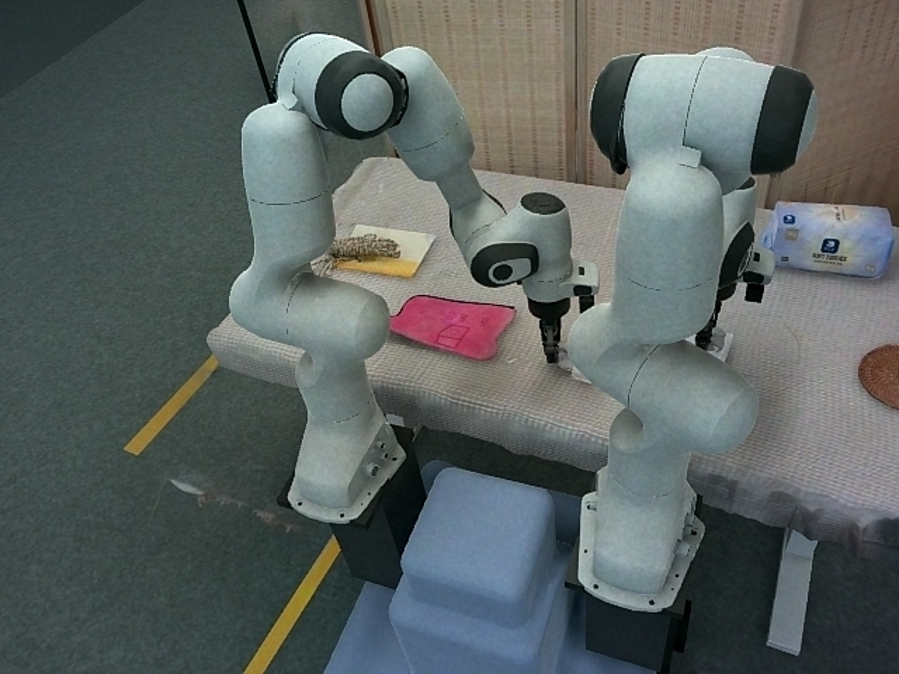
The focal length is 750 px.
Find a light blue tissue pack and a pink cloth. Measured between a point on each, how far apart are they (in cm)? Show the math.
Light blue tissue pack: pixel (819, 240), depth: about 145.8 cm
Pink cloth: pixel (474, 325), depth: about 152.1 cm
Difference in the image plane: about 68.9 cm
Depth difference = 152.1 - 145.8 = 6.3 cm
Straight-line distance = sqrt(difference in the image plane^2 + depth difference^2) = sqrt(68.9^2 + 6.3^2) = 69.2 cm
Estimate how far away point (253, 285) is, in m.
1.051
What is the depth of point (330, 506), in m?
1.238
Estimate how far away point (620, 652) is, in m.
1.383
